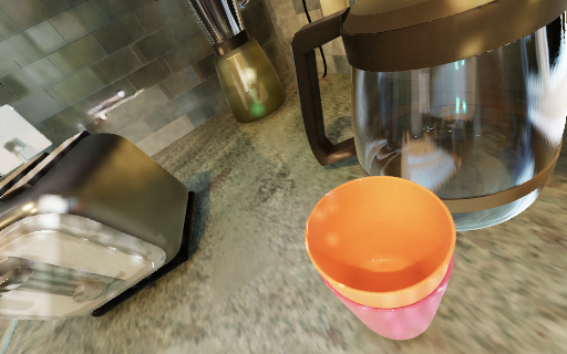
**Question:** Depth check: which is nearer the camera, the spot at (102, 138) or the pink plastic cup near (377, 319)?
(1) the spot at (102, 138)
(2) the pink plastic cup near (377, 319)
**Answer:** 2

**Question:** Depth check: which is nearer the camera, the container near (251, 90) or the spot at (461, 256)?
(1) the spot at (461, 256)
(2) the container near (251, 90)
**Answer:** 1

**Question:** Depth check: which is nearer the camera, the toaster near (72, 261) or the spot at (255, 169)?
(1) the toaster near (72, 261)
(2) the spot at (255, 169)
**Answer:** 1

**Question:** Depth check: which is nearer the camera, the spot at (328, 225) or the spot at (276, 288)?
(1) the spot at (276, 288)
(2) the spot at (328, 225)
**Answer:** 2

**Question:** So how far away from us is the spot at (352, 210) in this picture?
(1) 29.0 centimetres
(2) 10.7 centimetres
(3) 17.6 centimetres
(4) 47.7 centimetres
**Answer:** 3

**Question:** How far off is the spot at (527, 305) from whoever took this picture?
(1) 31.4 centimetres
(2) 16.3 centimetres
(3) 4.4 centimetres
(4) 8.5 centimetres
**Answer:** 2

**Question:** How far does the toaster near (72, 261) sit from the container near (251, 90)?
(1) 20.8 centimetres
(2) 42.8 centimetres
**Answer:** 2

